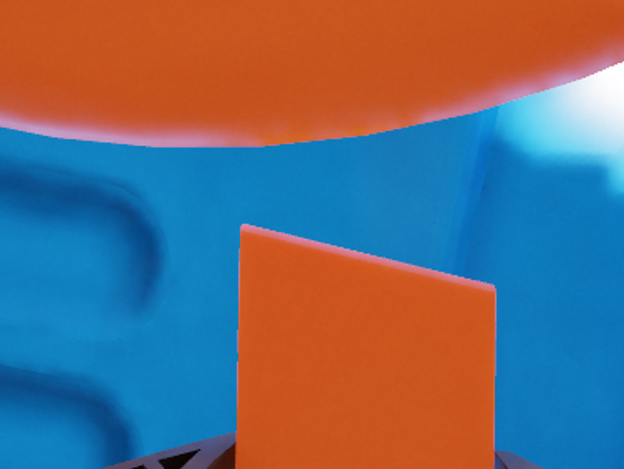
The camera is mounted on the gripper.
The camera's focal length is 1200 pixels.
<question>Where along the depth axis is the spot at (462, 451), counting from the camera (cm)? A rough figure will do.</question>
<answer>Roughly 11 cm.</answer>
<question>What depth would a depth sensor at the camera report for the spot at (172, 378) (cm)? A rough figure will do.</question>
<answer>Roughly 17 cm.</answer>
<question>Looking at this photo, what's the depth of the spot at (270, 176) (cm)? A rough figure will do.</question>
<answer>Roughly 16 cm.</answer>
<question>Can you tell how far the spot at (47, 367) is from the camera (cm)? A rough figure will do.</question>
<answer>Roughly 17 cm.</answer>
<question>Let me know the depth of the spot at (187, 410). (in cm) A rough figure will do.</question>
<answer>Roughly 17 cm.</answer>
<question>Guess how far the spot at (373, 194) is from the lens. (in cm) A rough figure will do.</question>
<answer>Roughly 16 cm.</answer>
<question>Distance between the spot at (373, 194) and the spot at (540, 463) please
(in cm) A rough figure will do.</question>
<answer>Roughly 5 cm.</answer>
<question>How far does the spot at (540, 463) lie from the point of view of this shot (cm)? A rough figure will do.</question>
<answer>Roughly 17 cm.</answer>
